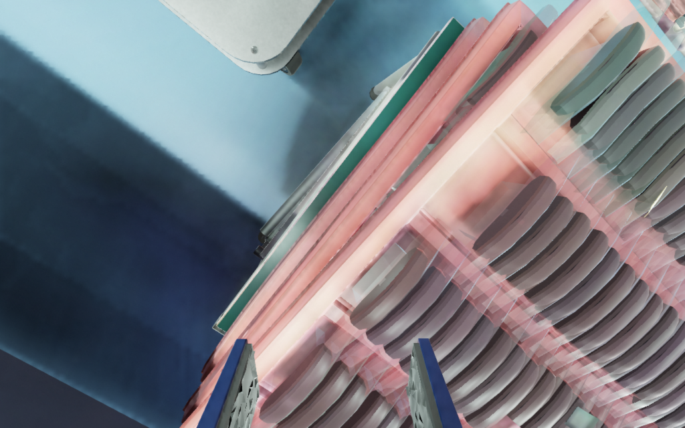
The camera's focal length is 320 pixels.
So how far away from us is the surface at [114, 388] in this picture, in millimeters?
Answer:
around 1010 millimeters
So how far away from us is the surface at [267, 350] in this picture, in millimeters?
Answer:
around 297 millimeters
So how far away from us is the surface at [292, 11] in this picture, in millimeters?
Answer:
around 536 millimeters
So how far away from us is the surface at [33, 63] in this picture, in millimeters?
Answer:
around 828 millimeters
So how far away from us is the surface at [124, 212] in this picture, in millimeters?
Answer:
around 916 millimeters
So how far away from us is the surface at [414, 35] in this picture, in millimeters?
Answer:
around 901 millimeters
